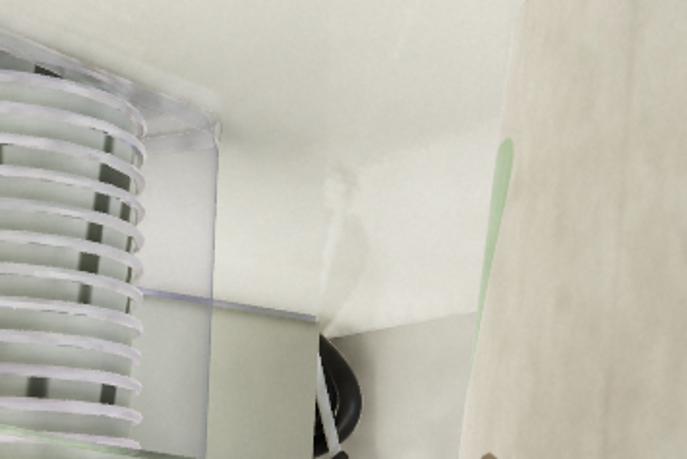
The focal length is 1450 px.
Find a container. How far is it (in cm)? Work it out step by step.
Pixel: (109, 320)
Edge pixels: (40, 441), (51, 48)
Size in the image = sqrt((51 - 40)**2 + (441 - 48)**2) = 393 px
Actual size ~ 11.4 cm
Depth = focal length * actual size / size in the image = 1450 * 11.4 / 393 = 42.1 cm
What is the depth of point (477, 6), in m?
0.379
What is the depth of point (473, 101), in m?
0.456
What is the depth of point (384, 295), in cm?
79.1
